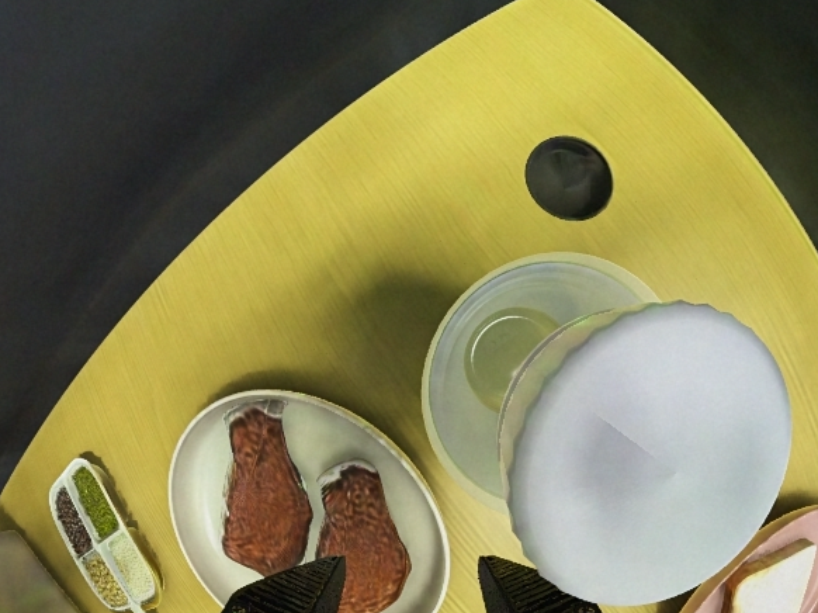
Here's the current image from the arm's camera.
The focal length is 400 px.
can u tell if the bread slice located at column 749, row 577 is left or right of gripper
Right.

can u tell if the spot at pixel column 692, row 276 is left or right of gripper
Right.

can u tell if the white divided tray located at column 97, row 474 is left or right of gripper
Left.

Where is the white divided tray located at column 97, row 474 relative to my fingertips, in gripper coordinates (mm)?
Left by 301 mm, then down by 60 mm, then forward by 135 mm.

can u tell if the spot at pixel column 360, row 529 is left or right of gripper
Left.

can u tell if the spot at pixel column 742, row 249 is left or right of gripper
Right.

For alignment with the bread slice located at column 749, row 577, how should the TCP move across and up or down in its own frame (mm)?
Right by 244 mm, then down by 98 mm.

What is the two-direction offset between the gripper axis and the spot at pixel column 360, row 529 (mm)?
Left by 33 mm, then down by 35 mm.

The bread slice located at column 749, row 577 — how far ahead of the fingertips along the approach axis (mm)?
29 mm.

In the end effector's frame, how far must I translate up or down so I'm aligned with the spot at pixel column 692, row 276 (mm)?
Up by 123 mm.

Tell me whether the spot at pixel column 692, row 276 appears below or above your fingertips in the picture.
Above.

